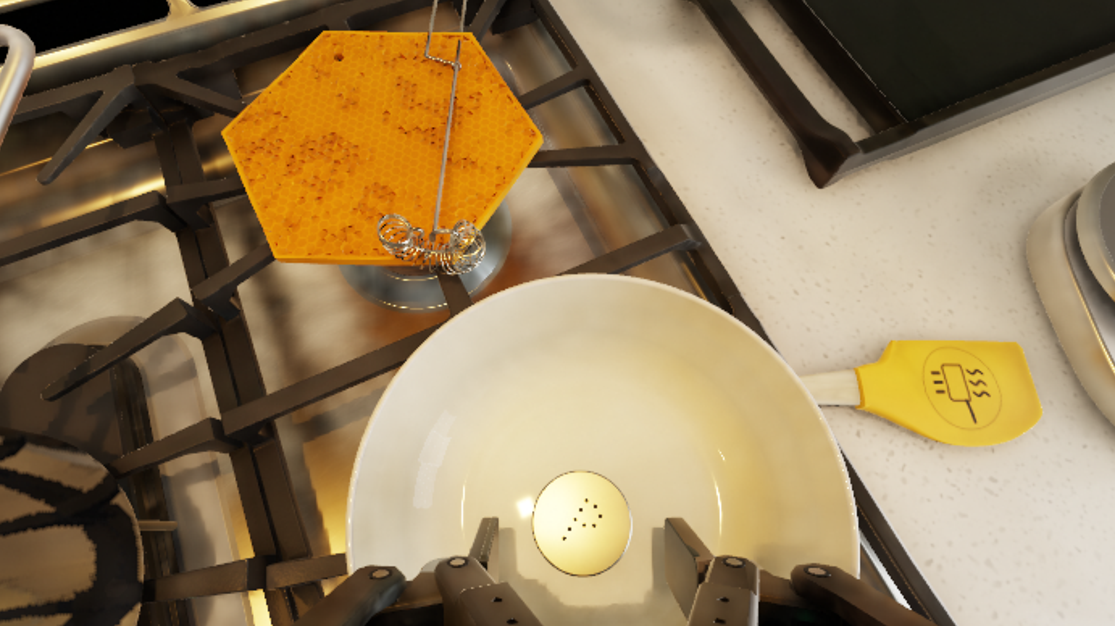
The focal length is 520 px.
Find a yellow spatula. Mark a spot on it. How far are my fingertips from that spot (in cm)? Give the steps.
Where the fingertips would meet: at (581, 542), depth ≈ 18.4 cm
Yellow spatula: at (939, 389), depth ≈ 29.7 cm
Ahead = object depth − fingertip depth = 29.7 − 18.4 = 11.3 cm
Right of the fingertips ≈ 21.4 cm
Down from the fingertips ≈ -4.2 cm
Distance = √(ahead² + right² + down²) = √(11.3² + 21.4² + (-4.2)²) = 24.6 cm
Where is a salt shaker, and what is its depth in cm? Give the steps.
Position in the image: (565, 509)
Edges: (545, 487), (619, 561)
Apparent span = √((619 − 545)² + (561 − 487)²) = 105 px
Real span ≈ 3.1 cm
Distance = focal length × real span ÷ apparent span = 520 × 3.1 ÷ 105 = 15.4 cm
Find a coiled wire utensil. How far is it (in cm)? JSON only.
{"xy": [462, 241], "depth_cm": 25.3}
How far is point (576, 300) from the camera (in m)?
0.23
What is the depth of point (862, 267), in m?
0.34
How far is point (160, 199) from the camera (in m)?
0.31
